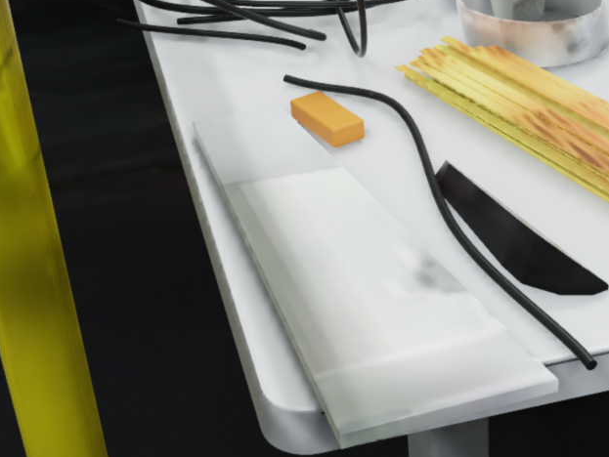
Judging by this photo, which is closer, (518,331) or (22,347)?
(518,331)

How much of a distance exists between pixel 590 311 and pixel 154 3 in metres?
0.472

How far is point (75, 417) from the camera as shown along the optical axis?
0.912 metres

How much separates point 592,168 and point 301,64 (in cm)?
24.9

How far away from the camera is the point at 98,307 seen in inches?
76.78

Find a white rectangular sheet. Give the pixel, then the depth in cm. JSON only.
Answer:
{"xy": [378, 295], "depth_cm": 56.5}

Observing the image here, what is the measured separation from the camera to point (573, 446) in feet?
5.229

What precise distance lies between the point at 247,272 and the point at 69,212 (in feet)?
5.462

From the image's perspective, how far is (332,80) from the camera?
79.1 centimetres

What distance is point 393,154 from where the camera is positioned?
0.698 meters

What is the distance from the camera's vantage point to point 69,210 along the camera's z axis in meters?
2.225

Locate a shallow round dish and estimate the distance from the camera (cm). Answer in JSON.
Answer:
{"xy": [550, 12], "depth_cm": 85.0}

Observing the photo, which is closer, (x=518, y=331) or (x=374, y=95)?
(x=518, y=331)

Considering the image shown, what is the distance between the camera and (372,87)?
777mm

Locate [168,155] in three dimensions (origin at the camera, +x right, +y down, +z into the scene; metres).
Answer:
(-0.271, -0.145, 2.377)

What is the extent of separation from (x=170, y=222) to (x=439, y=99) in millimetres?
1444

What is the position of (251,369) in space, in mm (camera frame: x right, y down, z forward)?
(-24, 65, 551)

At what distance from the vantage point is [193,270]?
2.020m

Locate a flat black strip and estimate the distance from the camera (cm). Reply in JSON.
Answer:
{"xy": [551, 270], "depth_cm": 56.7}

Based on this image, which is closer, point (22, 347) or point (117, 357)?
point (22, 347)
